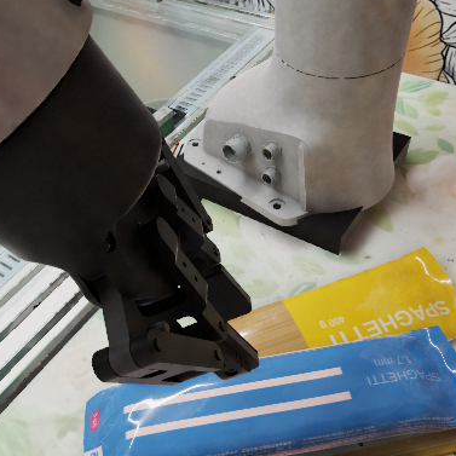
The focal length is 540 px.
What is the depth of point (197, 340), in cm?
21.5
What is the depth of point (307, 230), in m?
0.517
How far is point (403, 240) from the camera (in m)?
0.522
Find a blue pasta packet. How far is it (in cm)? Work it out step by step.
Pixel: (120, 443)
Opposite edges: (271, 355), (289, 454)
Span in the image = √((289 − 271)² + (454 − 355)²) = 101 px
Physical span ≈ 7.1 cm
Depth = focal length × physical span ÷ span in the image = 540 × 7.1 ÷ 101 = 38.0 cm
